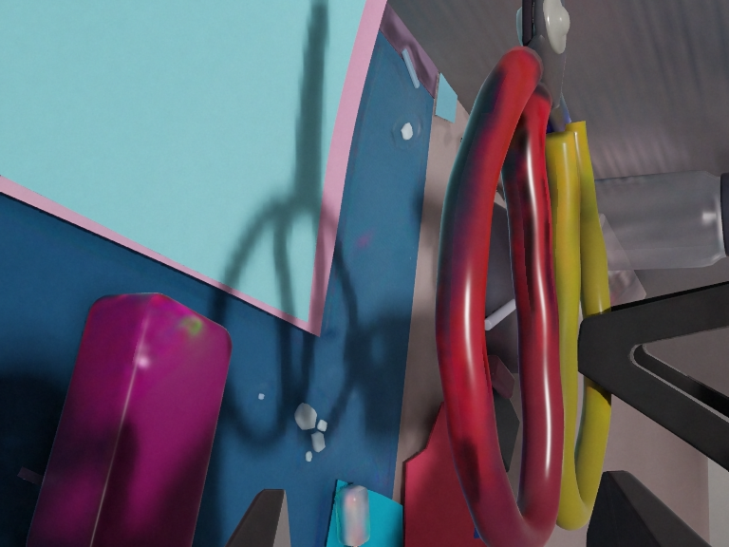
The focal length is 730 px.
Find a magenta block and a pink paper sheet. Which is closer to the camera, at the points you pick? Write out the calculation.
Magenta block: pixel (124, 369), depth: about 22.4 cm
Pink paper sheet: pixel (345, 105), depth: about 38.8 cm
Depths: 22.4 < 38.8
Closer to the camera: magenta block
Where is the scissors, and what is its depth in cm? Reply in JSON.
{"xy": [559, 167], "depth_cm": 17.9}
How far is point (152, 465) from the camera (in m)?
0.227
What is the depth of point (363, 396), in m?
0.401
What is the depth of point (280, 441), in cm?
33.4
